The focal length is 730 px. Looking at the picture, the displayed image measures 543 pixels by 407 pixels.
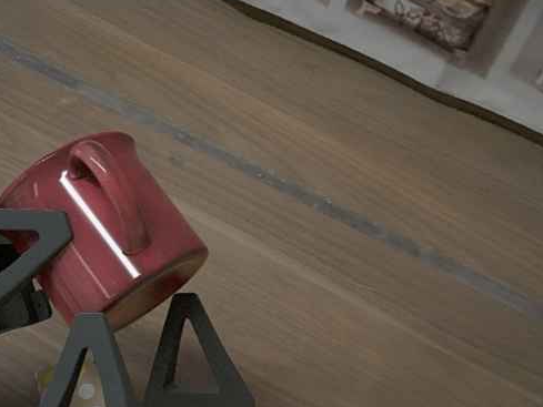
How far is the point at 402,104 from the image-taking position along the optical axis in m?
0.846

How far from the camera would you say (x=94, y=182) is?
14.21 inches

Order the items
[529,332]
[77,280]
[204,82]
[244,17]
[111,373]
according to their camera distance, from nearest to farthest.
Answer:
[111,373], [77,280], [529,332], [204,82], [244,17]

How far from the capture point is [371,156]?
78.9 centimetres

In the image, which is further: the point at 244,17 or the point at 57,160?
the point at 244,17

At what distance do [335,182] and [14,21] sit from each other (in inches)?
15.45

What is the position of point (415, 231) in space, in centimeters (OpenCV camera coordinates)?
(14.6, 2.8, 74.0)

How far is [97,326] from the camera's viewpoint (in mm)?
328

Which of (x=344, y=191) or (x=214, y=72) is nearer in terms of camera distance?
(x=344, y=191)

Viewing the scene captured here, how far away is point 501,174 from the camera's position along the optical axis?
2.656ft

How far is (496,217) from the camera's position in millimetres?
771

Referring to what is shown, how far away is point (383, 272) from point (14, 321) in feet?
1.277

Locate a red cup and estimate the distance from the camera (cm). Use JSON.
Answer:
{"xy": [119, 234], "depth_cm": 35.3}

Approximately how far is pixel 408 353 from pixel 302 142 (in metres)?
0.253

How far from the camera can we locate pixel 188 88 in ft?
2.618

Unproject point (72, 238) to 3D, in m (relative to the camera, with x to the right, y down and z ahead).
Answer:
(-0.095, 0.017, 0.351)

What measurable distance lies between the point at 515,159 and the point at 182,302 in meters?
0.529

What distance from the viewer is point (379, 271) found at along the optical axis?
0.703m
